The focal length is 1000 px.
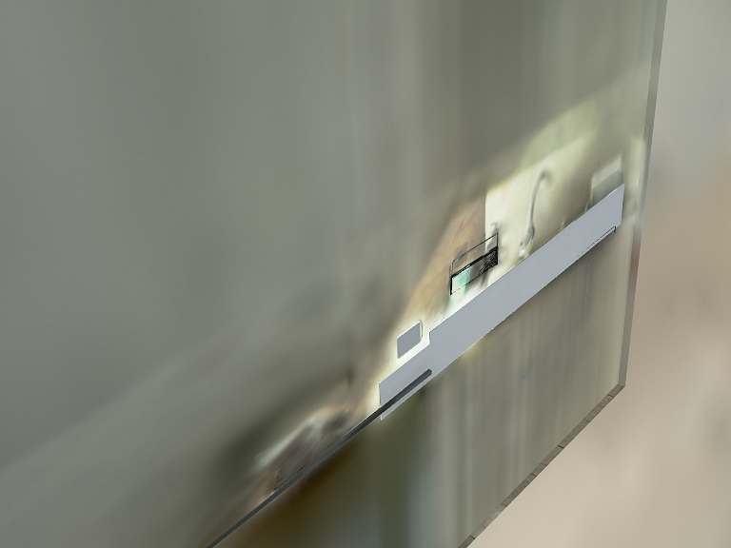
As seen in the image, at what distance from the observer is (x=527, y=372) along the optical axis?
12.195 feet

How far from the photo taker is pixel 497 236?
321.6cm

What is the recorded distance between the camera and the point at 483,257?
3.180 metres

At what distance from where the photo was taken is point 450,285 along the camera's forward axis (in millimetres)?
3082
